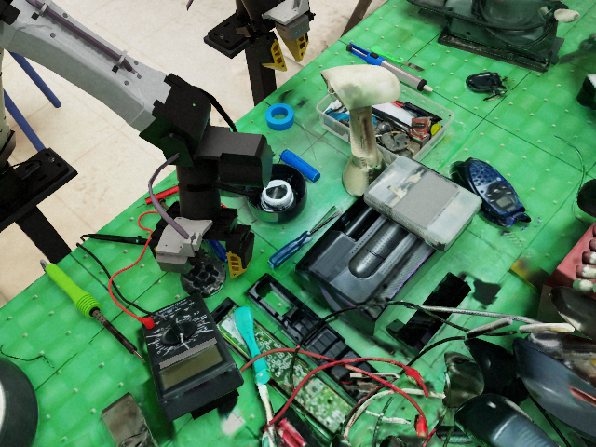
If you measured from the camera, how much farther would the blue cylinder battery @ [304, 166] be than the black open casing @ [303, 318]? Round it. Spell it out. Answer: Fourteen centimetres
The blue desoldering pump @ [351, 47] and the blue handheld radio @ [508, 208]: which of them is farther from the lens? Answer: The blue desoldering pump
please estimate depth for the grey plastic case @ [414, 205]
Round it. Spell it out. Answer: Seventy-seven centimetres
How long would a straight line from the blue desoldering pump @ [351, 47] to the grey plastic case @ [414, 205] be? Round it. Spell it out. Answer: Forty-five centimetres
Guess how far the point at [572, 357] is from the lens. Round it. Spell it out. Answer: Sixty-six centimetres
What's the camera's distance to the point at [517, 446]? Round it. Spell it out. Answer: Sixty-two centimetres
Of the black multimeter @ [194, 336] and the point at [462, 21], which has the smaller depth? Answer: The black multimeter @ [194, 336]
